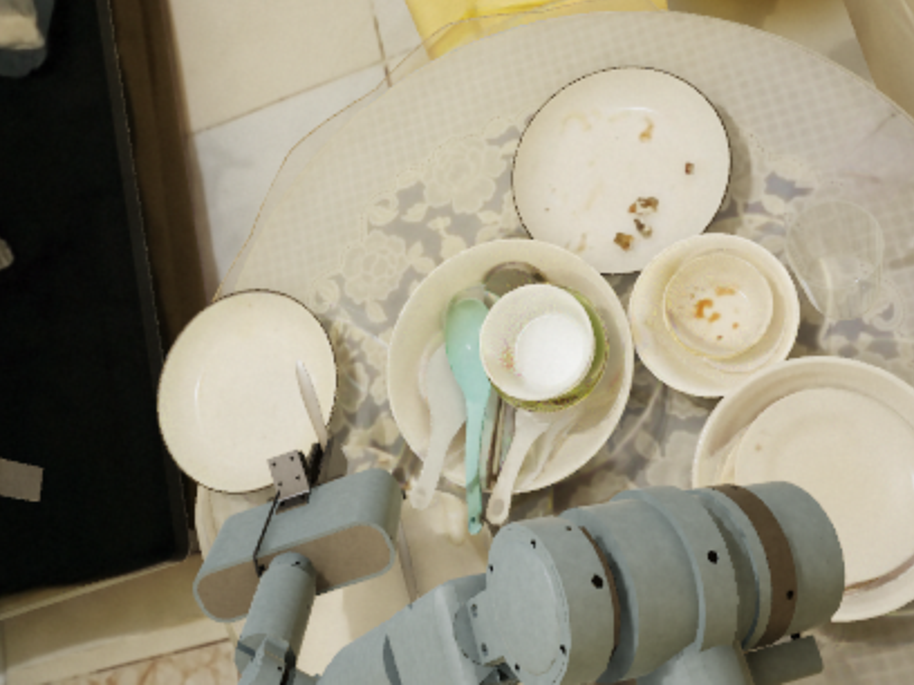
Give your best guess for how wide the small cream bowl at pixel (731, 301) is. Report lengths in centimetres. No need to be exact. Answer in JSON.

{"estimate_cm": 9}

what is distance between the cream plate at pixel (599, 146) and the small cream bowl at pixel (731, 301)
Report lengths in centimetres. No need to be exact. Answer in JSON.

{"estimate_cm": 20}

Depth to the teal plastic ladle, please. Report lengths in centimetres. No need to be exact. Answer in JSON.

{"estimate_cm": 111}

